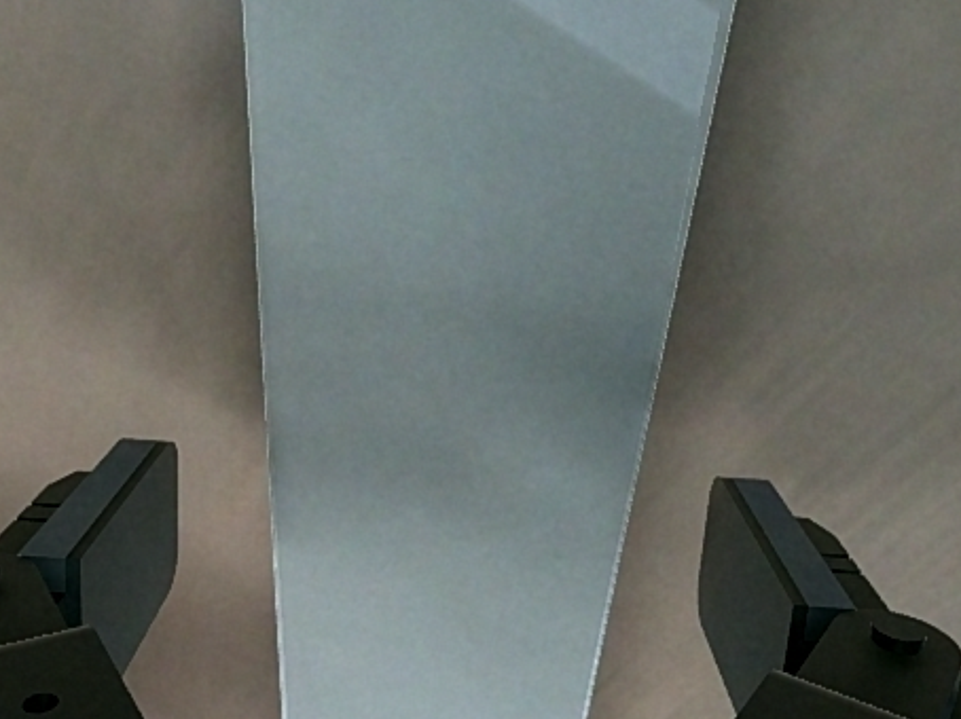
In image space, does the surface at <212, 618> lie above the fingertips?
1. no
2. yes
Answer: 1
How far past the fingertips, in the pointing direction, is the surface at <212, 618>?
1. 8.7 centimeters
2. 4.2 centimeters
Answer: 2
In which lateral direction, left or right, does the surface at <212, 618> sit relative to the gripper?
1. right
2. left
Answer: 2
